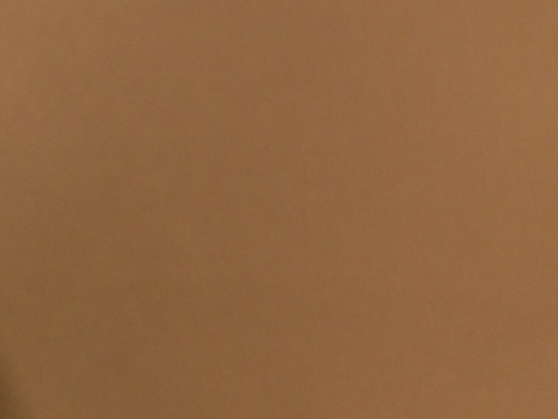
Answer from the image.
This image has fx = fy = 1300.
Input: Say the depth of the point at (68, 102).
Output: 0.195 metres
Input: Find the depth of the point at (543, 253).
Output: 0.207 metres
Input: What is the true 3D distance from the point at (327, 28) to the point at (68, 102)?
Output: 0.041 metres
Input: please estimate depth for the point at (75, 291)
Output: 0.199 metres
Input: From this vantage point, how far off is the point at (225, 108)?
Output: 0.198 metres
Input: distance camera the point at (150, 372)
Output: 0.202 metres
